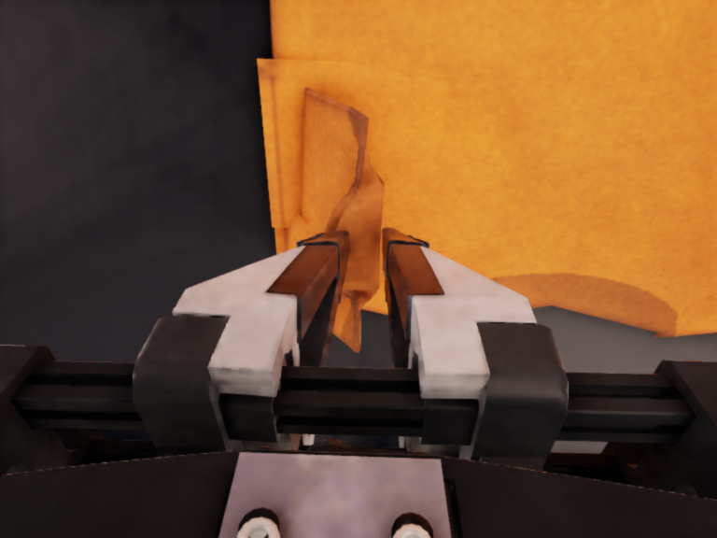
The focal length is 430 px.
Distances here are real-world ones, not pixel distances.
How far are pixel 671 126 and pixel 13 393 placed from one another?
0.256 m

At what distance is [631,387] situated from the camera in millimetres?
87

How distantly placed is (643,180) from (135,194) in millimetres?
262

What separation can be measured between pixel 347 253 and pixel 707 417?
10.8cm

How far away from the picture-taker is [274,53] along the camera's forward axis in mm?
188

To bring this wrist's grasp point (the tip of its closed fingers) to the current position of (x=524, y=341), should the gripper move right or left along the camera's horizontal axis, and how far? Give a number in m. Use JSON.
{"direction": "right", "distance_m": 0.029}

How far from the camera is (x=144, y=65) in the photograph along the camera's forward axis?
198 mm

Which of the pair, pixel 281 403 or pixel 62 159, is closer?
pixel 281 403

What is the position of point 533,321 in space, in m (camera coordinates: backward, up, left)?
(-0.086, -0.010, -0.035)

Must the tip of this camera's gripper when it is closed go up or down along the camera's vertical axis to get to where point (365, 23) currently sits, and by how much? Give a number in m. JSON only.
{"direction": "up", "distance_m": 0.089}

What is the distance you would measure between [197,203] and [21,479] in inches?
7.45

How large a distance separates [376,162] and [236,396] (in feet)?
0.505

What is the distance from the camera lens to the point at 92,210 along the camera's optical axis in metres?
0.242

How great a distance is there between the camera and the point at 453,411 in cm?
8.3

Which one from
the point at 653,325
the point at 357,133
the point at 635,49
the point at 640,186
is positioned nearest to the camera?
the point at 357,133

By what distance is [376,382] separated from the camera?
0.088m

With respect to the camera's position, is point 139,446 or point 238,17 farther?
point 238,17

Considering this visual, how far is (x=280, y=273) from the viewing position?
0.107 metres

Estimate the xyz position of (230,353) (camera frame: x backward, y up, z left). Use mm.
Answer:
(-79, -15, 23)

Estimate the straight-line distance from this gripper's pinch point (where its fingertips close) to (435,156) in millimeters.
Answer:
71

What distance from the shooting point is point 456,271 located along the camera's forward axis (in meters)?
0.110

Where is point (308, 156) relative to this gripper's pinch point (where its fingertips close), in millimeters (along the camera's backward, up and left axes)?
(-36, 40, 26)

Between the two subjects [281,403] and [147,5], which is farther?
[147,5]

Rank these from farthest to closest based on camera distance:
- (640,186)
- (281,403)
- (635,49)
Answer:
(640,186) > (635,49) > (281,403)

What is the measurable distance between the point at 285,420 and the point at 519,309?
5.3 cm

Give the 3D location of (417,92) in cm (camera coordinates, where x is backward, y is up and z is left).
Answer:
(-19.5, 7.9, -2.7)

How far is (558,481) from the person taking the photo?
0.199ft
